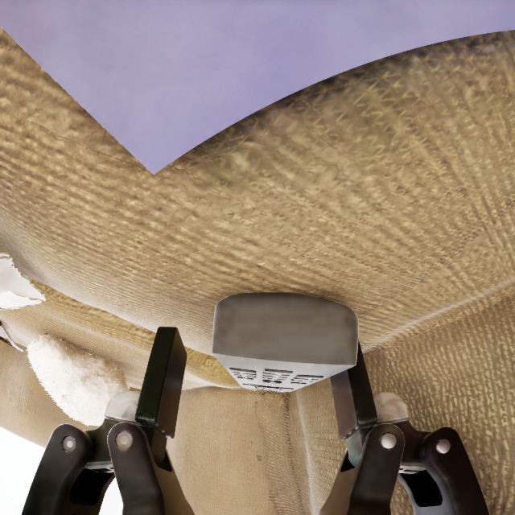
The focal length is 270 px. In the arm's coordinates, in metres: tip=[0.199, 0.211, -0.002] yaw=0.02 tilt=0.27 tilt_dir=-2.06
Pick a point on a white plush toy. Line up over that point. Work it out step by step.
White plush toy: pixel (81, 392)
Spot straight below the gripper: (258, 321)
Offset right in the picture: about -0.152 m
Offset up in the picture: about -0.120 m
Picture right, in the arm's axes = (cos(yaw), sin(yaw)) = (cos(0.02), sin(0.02)) = (1.000, 0.020)
Picture up, in the arm's axes = (-sin(yaw), cos(yaw)) = (-0.020, 1.000)
Move = offset right * picture right + offset up * picture up = -0.152 * (1.000, 0.020) + (-0.120) * (-0.020, 1.000) = (-0.150, -0.123) m
Goal = tip + move = (0.199, 0.211) + (-0.150, -0.123) = (0.049, 0.088) m
Distance to move = sqrt((-0.150)^2 + (-0.123)^2) = 0.194 m
Lined up to begin with (within 0.02 m)? 0.194 >= 0.02, so no
